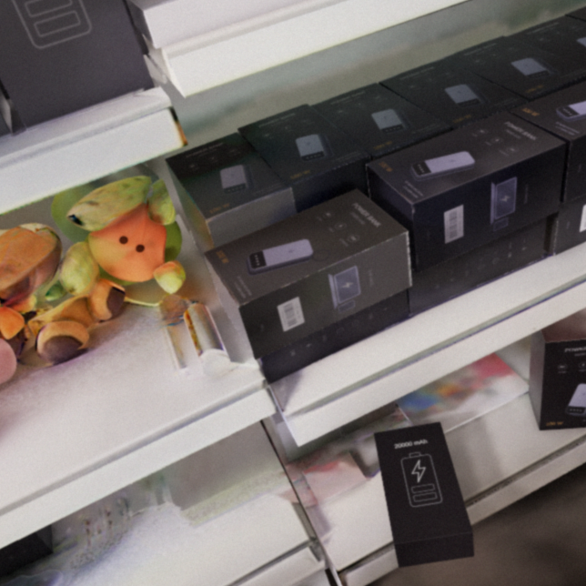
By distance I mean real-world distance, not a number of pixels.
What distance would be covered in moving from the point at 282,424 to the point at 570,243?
1.499 ft

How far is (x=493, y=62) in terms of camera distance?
802mm

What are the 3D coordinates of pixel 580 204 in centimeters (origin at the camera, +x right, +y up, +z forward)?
(32.5, 10.1, 69.1)

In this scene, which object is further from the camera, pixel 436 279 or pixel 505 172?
pixel 436 279

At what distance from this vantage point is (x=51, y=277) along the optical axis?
0.71 m

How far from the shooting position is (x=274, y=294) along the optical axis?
21.78 inches

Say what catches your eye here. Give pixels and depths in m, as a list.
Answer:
- black box (419, 540): 0.733 m
- power bank box (505, 156): 0.624 m

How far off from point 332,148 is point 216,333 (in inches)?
9.83

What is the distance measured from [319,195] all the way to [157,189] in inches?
7.56

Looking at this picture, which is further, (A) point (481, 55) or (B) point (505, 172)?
(A) point (481, 55)

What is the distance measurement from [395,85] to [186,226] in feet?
1.32

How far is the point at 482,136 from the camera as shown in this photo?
662mm

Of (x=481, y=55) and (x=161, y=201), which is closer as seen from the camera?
(x=161, y=201)

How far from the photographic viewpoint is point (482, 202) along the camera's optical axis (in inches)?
24.60

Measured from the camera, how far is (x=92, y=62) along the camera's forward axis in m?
0.44

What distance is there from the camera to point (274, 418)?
89.2 cm

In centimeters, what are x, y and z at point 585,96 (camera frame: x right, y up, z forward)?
(32.9, 22.0, 68.8)

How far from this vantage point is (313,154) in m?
0.70
